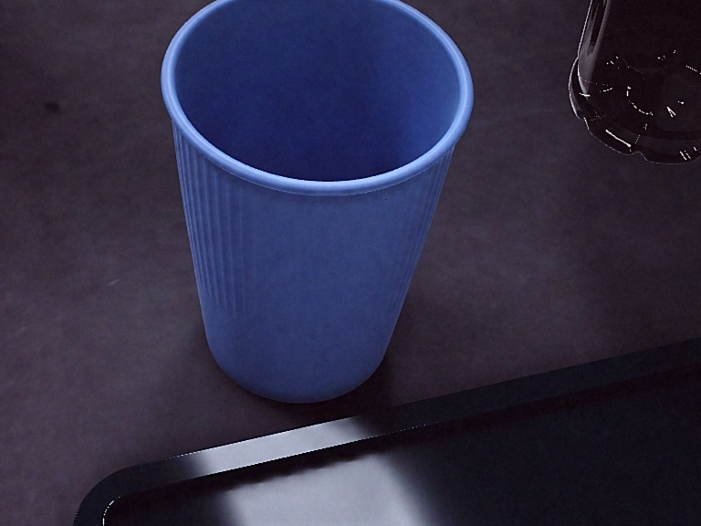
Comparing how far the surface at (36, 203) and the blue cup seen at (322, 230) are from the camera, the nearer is the blue cup seen at (322, 230).
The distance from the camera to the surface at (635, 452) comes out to 0.531 m.
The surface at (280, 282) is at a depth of 0.485 m.
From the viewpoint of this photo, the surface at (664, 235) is 0.599 m away.
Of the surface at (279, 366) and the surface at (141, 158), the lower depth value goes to the surface at (279, 366).
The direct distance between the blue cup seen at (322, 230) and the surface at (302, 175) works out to 0.086 m.
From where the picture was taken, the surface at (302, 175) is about 0.548 m away.
